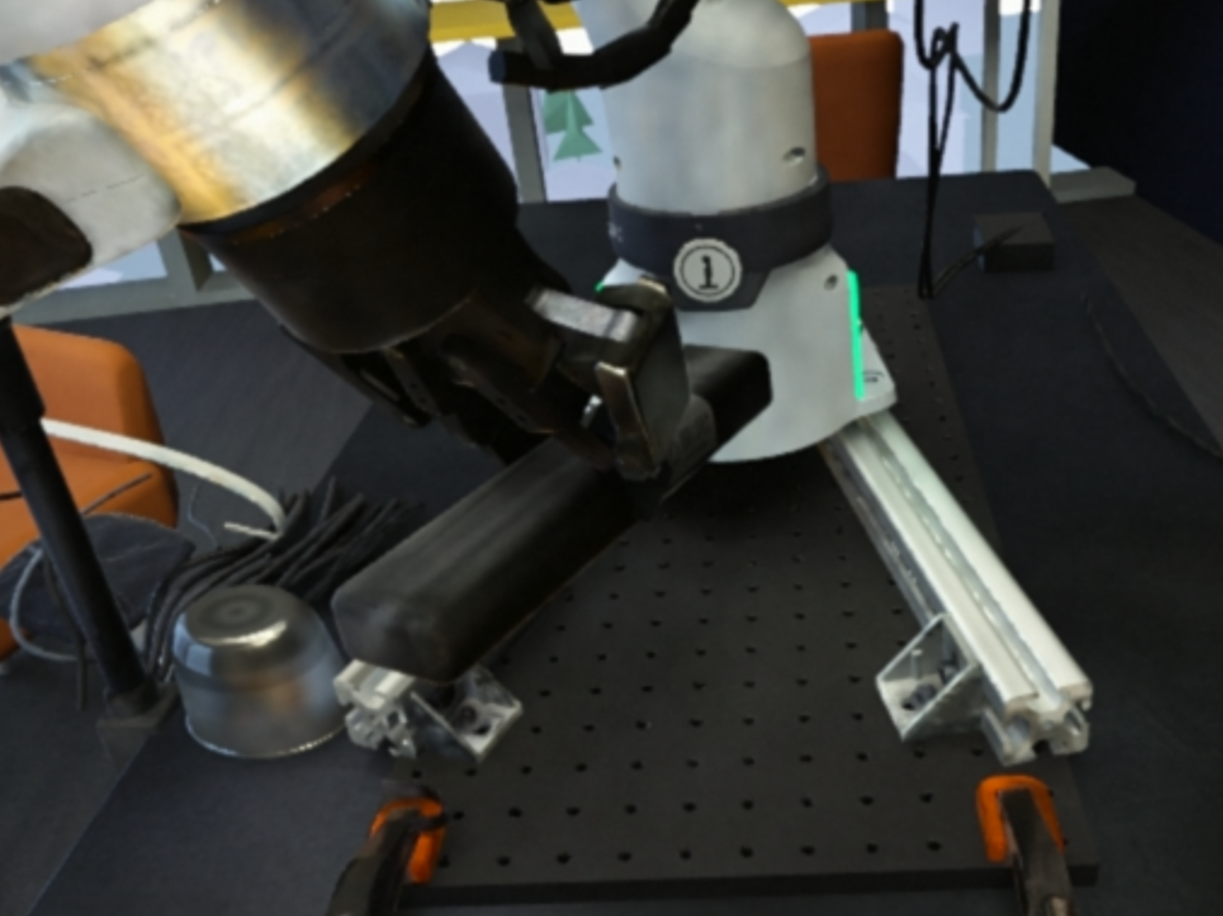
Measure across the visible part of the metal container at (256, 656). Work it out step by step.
Physical span ≈ 8.8 cm
Opposite edges: (239, 585), (280, 756)
Apparent span = √((280 − 239)² + (756 − 585)²) = 176 px
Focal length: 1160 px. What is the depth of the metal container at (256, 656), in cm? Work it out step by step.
Depth = focal length × physical span / apparent span = 1160 × 8.8 / 176 = 58.0 cm
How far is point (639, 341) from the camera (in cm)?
30.6
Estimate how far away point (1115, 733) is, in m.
0.532
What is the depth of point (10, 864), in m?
1.477
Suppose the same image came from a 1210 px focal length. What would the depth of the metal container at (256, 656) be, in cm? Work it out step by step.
Depth = focal length × physical span / apparent span = 1210 × 8.8 / 176 = 60.5 cm
